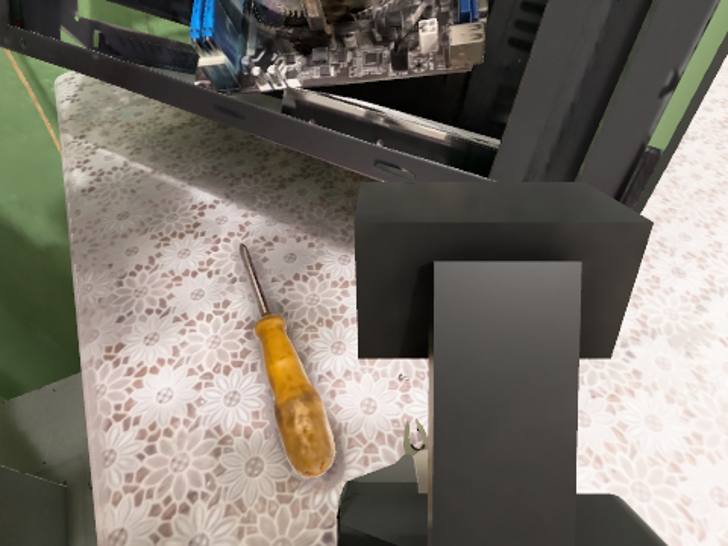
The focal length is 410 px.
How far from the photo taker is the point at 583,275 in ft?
0.198

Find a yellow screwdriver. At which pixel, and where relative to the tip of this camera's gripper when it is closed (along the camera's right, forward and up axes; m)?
(282, 367), offset (-0.068, 0.047, 0.032)

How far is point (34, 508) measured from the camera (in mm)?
586

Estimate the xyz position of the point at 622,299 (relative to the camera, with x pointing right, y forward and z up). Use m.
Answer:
(0.040, 0.062, -0.004)

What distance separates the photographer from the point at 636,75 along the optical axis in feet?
0.456

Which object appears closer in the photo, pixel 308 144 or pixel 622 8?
pixel 622 8

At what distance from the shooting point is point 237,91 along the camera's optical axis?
26.5cm

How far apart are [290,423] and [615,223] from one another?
0.180m

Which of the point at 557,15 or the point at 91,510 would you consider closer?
the point at 557,15

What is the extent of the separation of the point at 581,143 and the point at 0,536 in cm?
73.0

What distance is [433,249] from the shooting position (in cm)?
5.9

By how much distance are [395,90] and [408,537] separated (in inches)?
13.52

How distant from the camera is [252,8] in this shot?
0.928 feet

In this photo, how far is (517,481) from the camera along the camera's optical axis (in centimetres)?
5.7

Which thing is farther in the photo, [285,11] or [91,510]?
[91,510]

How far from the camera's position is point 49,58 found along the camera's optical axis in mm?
263

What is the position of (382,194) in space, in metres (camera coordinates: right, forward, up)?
(0.003, 0.070, 0.013)
